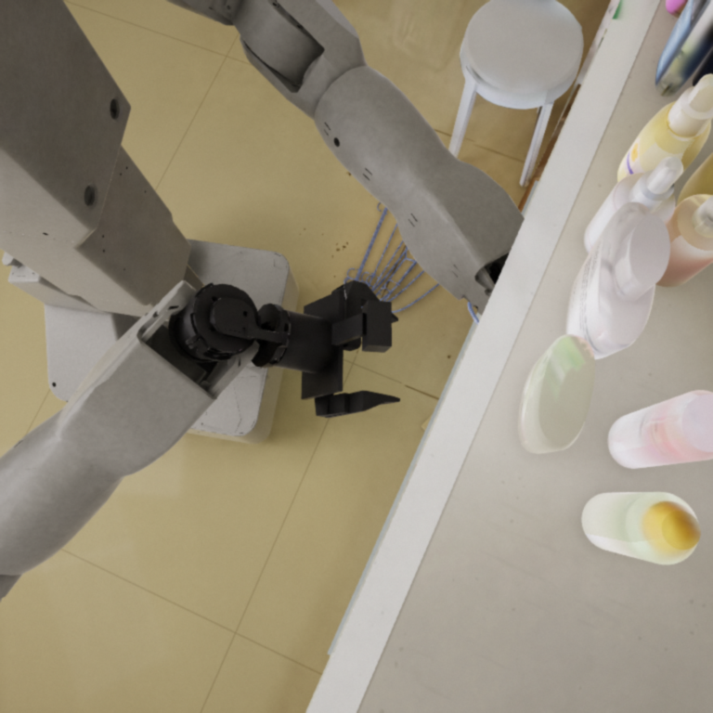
[request] What is the depth value of the white plastic stool seen at (x=529, y=38)?
(A) 1621 mm
(B) 1098 mm
[reply] A
[request] What is the depth value of the spot at (x=537, y=70)?
(A) 1600 mm
(B) 803 mm
[reply] A
[request] What is the depth value of the pale pink bottle seen at (x=663, y=429)?
(A) 957 mm
(B) 374 mm
(C) 599 mm
(D) 234 mm
[reply] B
